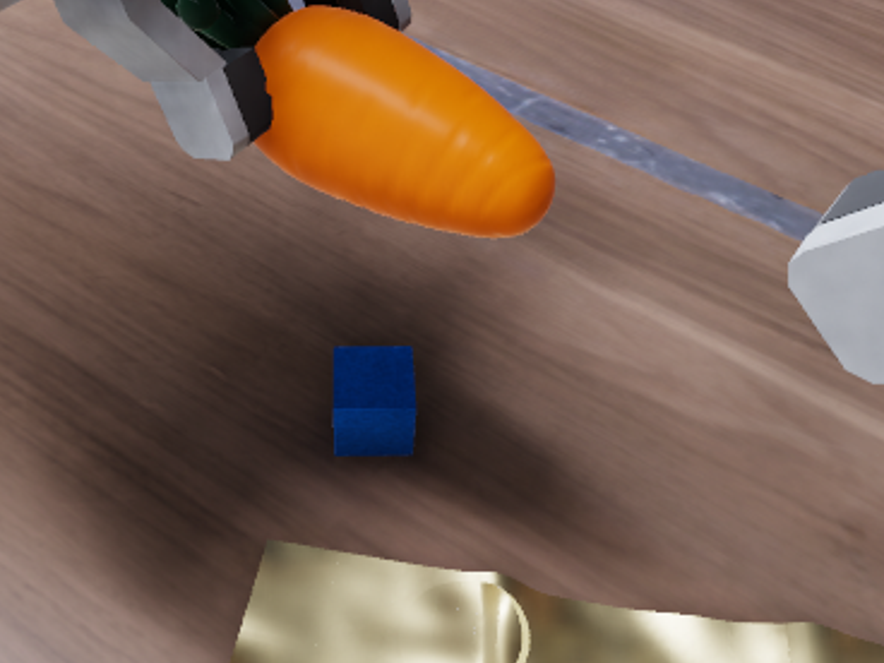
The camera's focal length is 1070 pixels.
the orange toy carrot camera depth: 21.0 centimetres
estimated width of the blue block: 2.4 centimetres
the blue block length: 3.5 centimetres
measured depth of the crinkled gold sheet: 29.1 centimetres
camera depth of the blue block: 32.6 centimetres
